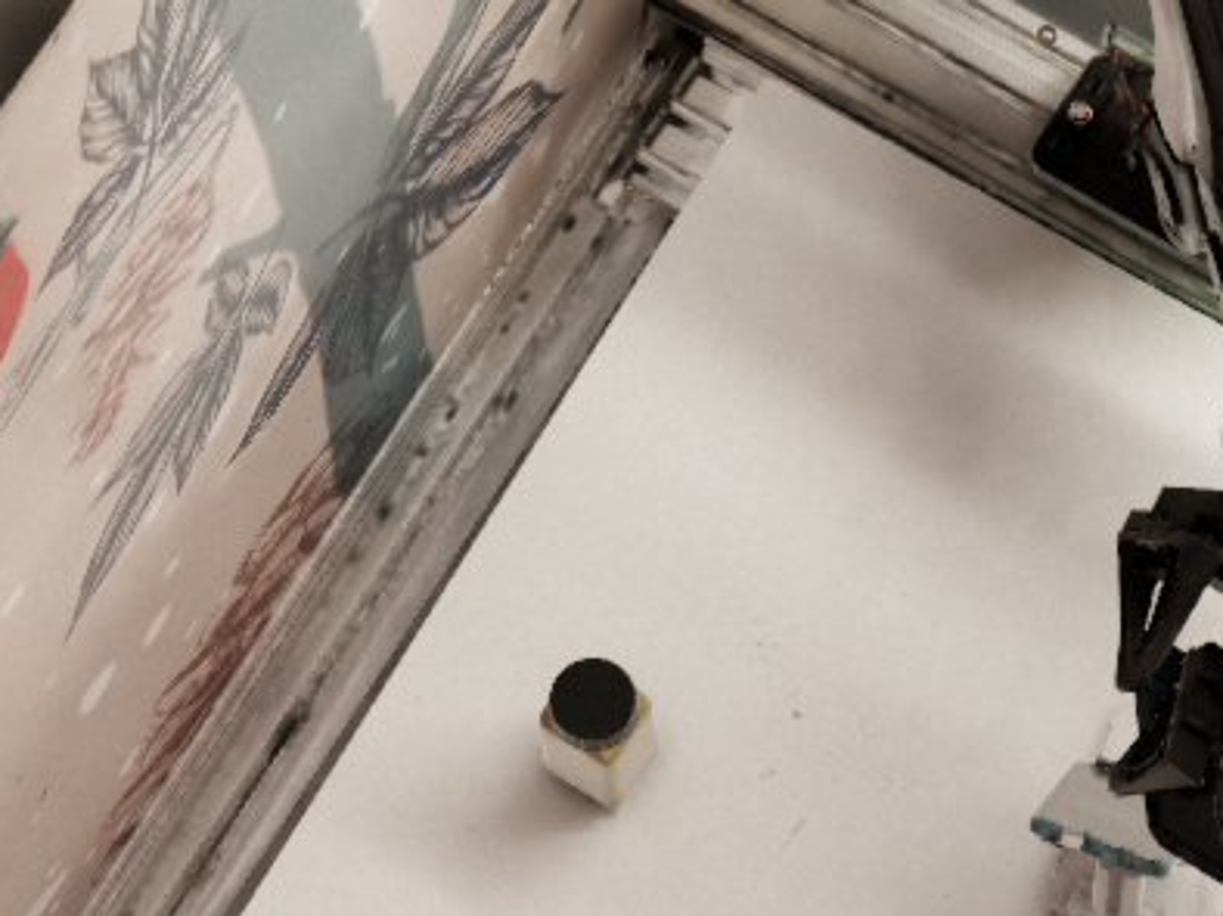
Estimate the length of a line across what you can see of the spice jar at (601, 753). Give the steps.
Real size ≈ 5.8 cm
Endpoints: (546, 764), (661, 742)
Size in the image = √((661 − 546)² + (764 − 742)²) = 117 px
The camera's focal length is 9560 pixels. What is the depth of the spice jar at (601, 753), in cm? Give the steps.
Distance from the camera = focal length × real size ÷ size in the image = 9560 × 5.8 ÷ 117 = 473.9 cm
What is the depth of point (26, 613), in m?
4.35
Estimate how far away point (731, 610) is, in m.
4.80
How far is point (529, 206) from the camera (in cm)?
488.4
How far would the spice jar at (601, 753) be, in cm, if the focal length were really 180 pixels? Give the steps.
Distance from the camera = focal length × real size ÷ size in the image = 180 × 5.8 ÷ 117 = 8.9 cm
